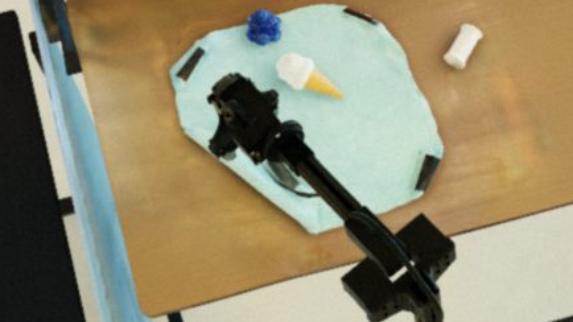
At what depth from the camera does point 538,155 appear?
59.28 inches

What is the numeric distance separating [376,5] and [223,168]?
29.7cm

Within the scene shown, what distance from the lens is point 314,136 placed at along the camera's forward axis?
1514mm

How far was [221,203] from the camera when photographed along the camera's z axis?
1.490 m

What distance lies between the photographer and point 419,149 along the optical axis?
1506 millimetres

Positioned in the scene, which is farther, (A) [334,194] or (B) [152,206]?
(B) [152,206]

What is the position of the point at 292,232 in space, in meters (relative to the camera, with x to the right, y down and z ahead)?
(0.007, 0.088, 1.476)

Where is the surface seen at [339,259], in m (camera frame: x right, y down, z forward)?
(0.065, 0.120, 1.465)

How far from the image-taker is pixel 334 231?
147.6cm

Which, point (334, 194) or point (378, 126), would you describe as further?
point (378, 126)

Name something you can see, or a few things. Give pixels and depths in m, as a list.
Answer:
- white spool (468,33): 1.532 m
- ice cream cone (291,69): 1.500 m
- blue bumpy toy (264,31): 1.526 m

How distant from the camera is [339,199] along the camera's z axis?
1186mm

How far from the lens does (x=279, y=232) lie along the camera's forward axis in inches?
58.13

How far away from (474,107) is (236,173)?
313 mm

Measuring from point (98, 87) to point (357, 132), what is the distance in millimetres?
336

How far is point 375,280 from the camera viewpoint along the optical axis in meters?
1.126

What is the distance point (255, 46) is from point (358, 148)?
0.627 feet
